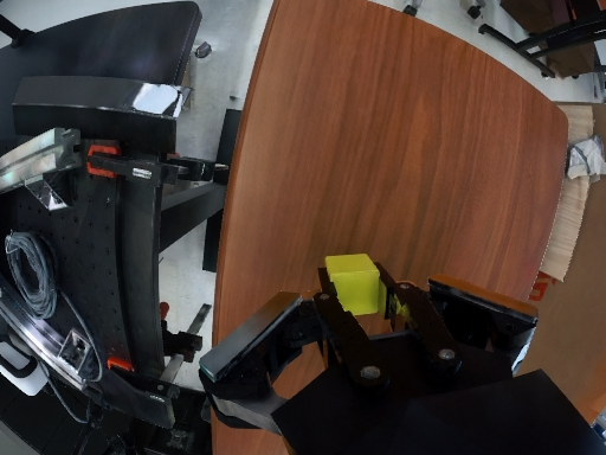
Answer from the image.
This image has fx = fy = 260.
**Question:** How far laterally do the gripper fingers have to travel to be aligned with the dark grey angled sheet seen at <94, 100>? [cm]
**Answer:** Left by 23.7cm.

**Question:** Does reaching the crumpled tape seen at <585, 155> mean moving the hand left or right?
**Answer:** Right.

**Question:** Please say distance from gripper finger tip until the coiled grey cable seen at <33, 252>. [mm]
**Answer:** 335mm.

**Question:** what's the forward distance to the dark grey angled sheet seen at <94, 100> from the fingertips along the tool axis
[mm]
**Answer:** 58mm.

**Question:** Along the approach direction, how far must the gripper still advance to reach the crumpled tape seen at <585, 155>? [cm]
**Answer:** 1.4cm.

